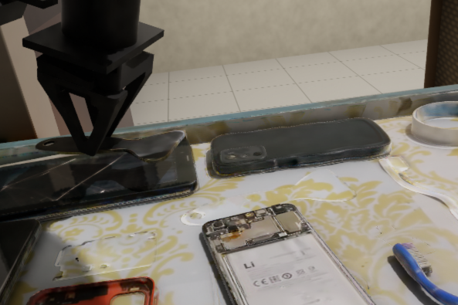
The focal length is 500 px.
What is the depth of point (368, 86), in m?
2.21
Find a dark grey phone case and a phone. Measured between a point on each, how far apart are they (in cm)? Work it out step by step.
Dark grey phone case: at (338, 146), depth ≈ 46.0 cm
Phone: at (269, 274), depth ≈ 30.9 cm
Gap in the image plane ≈ 12.4 cm
Depth gap = 46.0 − 30.9 = 15.1 cm
Straight-line distance = √(gap in the image plane² + depth gap²) = √(12.4² + 15.1²) = 19.5 cm
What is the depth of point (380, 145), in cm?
45.3
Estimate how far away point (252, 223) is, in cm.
36.4
